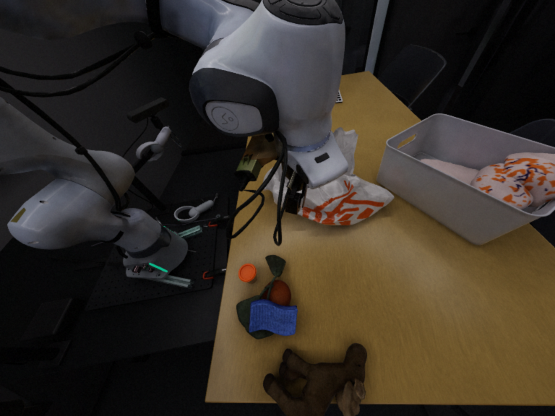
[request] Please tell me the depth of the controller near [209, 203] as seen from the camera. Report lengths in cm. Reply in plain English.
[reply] Relative to the camera, the controller near [209, 203] sits at a depth of 84.2 centimetres.
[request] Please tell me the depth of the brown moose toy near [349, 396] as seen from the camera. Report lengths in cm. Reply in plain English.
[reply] Relative to the camera, the brown moose toy near [349, 396] sits at a depth of 32.4 centimetres.
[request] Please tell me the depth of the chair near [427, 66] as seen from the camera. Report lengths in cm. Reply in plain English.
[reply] Relative to the camera, the chair near [427, 66] sits at a depth of 106.2 centimetres.
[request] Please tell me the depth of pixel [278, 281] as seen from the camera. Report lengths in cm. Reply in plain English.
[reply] Relative to the camera, pixel [278, 281] sits at a depth of 47.9 centimetres.
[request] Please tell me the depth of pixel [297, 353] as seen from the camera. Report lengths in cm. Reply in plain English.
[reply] Relative to the camera, pixel [297, 353] sits at a depth of 42.6 centimetres.
